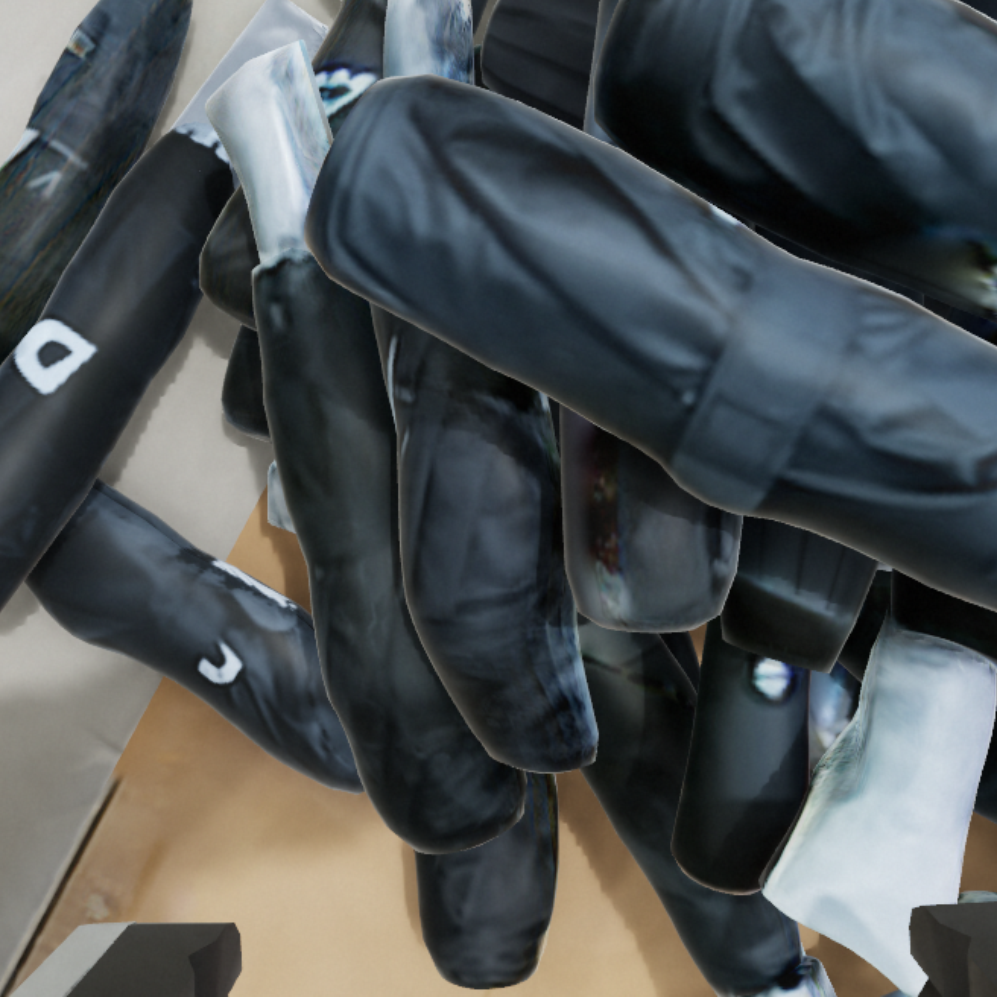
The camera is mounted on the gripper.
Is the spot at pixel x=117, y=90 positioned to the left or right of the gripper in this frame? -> Left
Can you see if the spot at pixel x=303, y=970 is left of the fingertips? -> Yep
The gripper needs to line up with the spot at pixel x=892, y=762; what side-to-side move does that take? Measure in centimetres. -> Right by 8.9 cm
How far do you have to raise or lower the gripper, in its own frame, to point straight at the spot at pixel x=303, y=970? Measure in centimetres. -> Down by 17.5 cm
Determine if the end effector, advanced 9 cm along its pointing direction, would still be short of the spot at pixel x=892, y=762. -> Yep
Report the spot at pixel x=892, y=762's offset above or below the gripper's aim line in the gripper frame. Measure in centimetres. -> Down by 2.6 cm
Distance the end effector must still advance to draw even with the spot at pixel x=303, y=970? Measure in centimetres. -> 28.5 cm
